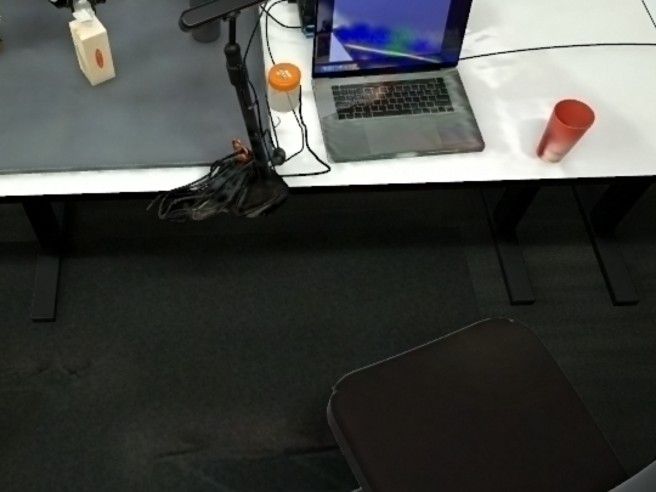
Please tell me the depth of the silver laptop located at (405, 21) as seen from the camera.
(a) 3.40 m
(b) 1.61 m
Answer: b
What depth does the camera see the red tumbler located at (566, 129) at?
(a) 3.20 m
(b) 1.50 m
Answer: b
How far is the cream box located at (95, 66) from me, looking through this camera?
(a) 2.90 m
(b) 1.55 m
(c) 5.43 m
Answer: b
